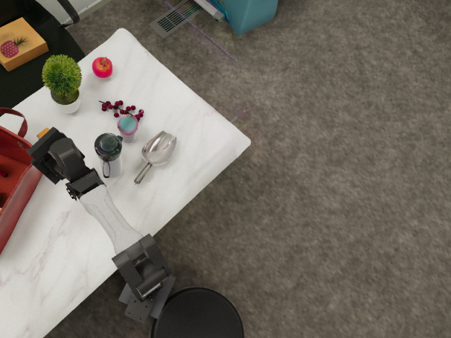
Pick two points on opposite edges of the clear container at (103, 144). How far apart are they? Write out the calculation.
Physical size ≈ 7.1 cm
Edges: (97, 155), (121, 155)
Size in the image = 121 - 97 = 24 px
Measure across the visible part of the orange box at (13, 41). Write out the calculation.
Physical size ≈ 18.3 cm
Edges: (5, 25), (24, 63)
Size in the image = sqrt((24 - 5)^2 + (63 - 25)^2) = 42 px
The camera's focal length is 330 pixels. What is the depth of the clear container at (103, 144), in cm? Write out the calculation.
Distance from the camera = focal length * physical size / size in the image = 330 * 7.1 / 24 = 97.6 cm
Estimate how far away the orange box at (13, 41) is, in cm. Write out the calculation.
Distance from the camera = focal length * physical size / size in the image = 330 * 18.3 / 42 = 143.8 cm
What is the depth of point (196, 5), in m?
2.33
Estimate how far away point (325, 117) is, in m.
2.24
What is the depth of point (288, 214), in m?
2.00
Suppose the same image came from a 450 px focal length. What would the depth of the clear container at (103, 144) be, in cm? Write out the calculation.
Distance from the camera = focal length * physical size / size in the image = 450 * 7.1 / 24 = 133.1 cm
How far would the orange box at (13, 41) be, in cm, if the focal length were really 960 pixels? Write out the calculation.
Distance from the camera = focal length * physical size / size in the image = 960 * 18.3 / 42 = 418.3 cm
